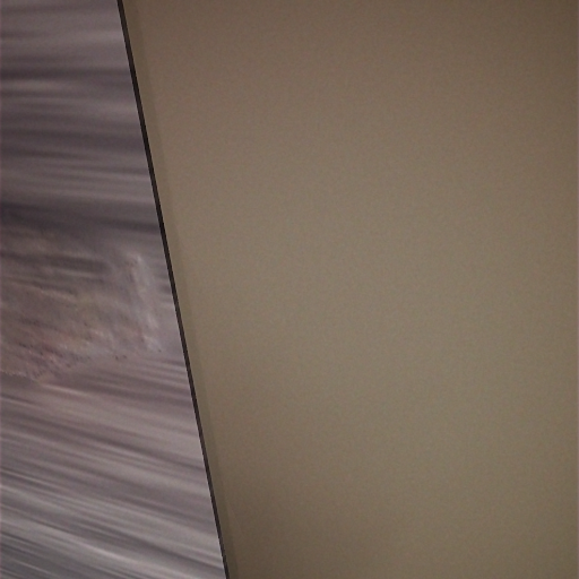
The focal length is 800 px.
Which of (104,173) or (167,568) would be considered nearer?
(104,173)

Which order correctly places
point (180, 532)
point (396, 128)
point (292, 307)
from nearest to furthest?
point (396, 128) < point (292, 307) < point (180, 532)

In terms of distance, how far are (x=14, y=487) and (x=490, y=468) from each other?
0.518 ft

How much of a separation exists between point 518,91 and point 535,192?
0.059 feet

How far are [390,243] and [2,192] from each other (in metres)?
0.10

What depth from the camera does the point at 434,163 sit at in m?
0.14

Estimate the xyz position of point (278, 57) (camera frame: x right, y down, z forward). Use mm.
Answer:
(-2, -43, 148)

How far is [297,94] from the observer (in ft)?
0.49

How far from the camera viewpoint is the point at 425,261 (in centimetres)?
15.5

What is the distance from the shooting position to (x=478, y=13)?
0.13 meters

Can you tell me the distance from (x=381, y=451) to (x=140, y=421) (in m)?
0.07

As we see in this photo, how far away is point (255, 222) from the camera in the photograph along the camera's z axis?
0.17 meters

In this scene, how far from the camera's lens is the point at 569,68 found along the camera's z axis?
0.418ft

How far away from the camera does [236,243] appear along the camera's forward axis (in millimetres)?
173

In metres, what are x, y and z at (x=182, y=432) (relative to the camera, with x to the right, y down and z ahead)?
(-0.028, 0.037, 0.208)

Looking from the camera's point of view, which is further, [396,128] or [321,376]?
[321,376]

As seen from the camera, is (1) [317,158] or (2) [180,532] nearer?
(1) [317,158]

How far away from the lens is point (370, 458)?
0.18m

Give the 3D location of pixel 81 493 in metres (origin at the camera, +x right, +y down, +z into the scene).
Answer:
(-0.062, 0.061, 0.241)

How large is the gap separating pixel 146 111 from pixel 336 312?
5.8 centimetres

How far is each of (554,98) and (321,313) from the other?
66 mm

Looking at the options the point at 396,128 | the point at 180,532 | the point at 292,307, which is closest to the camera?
the point at 396,128

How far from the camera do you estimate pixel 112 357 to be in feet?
0.68
